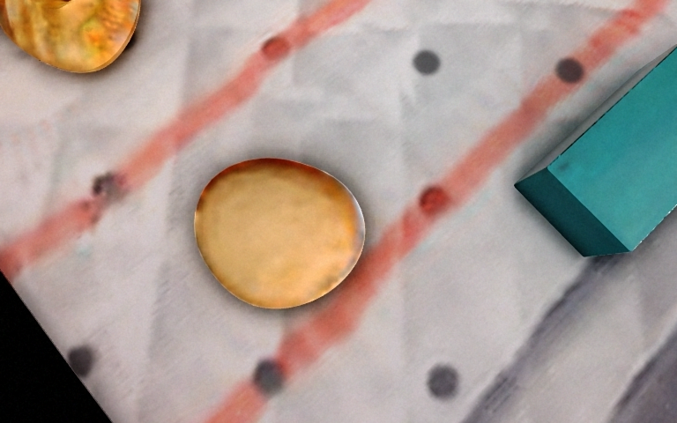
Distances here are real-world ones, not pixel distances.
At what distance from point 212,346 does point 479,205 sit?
8.2cm

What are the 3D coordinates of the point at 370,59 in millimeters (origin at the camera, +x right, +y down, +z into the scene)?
(10, -48, 108)

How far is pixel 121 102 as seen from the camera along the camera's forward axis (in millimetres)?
102

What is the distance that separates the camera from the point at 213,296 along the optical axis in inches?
3.61

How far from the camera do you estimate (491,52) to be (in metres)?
0.11

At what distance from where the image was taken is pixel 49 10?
9.5 centimetres

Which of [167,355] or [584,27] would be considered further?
[584,27]

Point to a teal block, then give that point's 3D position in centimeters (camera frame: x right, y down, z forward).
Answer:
[631, 157], at (7.4, -1.4, 8.7)

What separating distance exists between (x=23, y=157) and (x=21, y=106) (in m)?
0.02

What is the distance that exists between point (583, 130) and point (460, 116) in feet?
0.10

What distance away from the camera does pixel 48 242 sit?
93 mm

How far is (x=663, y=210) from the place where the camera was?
8.5cm

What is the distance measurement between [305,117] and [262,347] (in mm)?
66

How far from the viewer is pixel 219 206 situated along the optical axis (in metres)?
0.09

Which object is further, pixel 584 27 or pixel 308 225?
pixel 584 27

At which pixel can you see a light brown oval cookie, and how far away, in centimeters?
[256, 233], 8.6 centimeters

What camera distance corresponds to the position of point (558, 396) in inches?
3.52

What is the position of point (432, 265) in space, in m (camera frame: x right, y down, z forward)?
(0.026, 0.015, 0.095)
